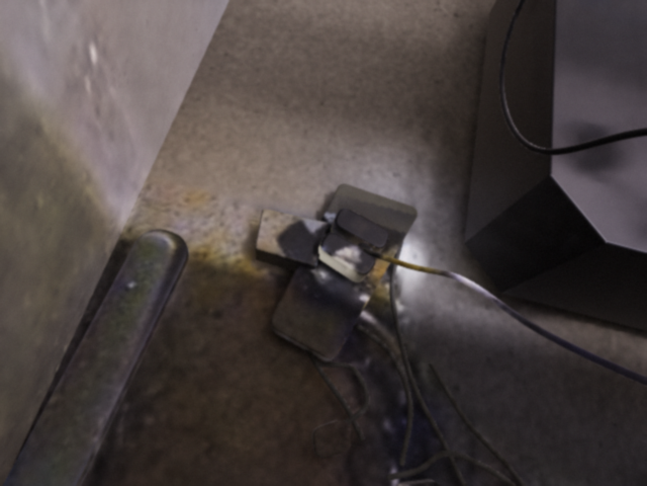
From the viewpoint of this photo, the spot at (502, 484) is 57.6 cm away.
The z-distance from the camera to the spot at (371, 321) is 62.8 cm.
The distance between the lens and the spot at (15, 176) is 37.8 cm.
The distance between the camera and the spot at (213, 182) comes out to 66.9 cm.
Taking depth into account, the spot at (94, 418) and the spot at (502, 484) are 51.4 cm apart.
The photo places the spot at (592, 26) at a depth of 55.3 cm.
